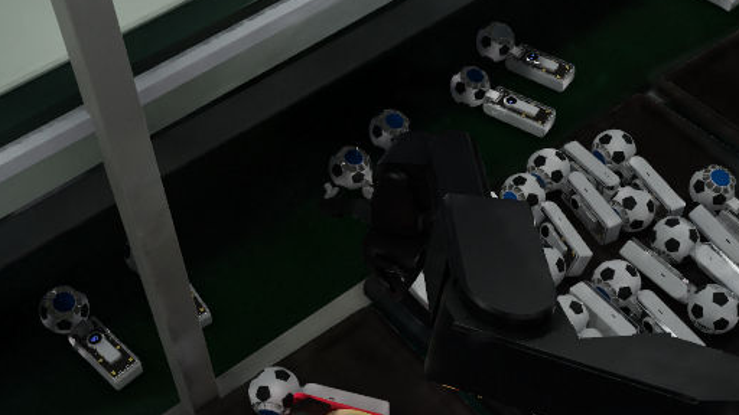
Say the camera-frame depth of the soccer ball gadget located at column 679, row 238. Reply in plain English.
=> Approximately 141 cm.
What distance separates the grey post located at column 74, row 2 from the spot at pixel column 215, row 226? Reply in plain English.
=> About 73 cm apart.
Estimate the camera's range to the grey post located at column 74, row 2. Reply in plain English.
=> Roughly 84 cm from the viewpoint.
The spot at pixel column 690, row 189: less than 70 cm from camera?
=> no
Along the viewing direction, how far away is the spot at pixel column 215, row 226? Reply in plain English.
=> The spot at pixel column 215, row 226 sits about 155 cm away.
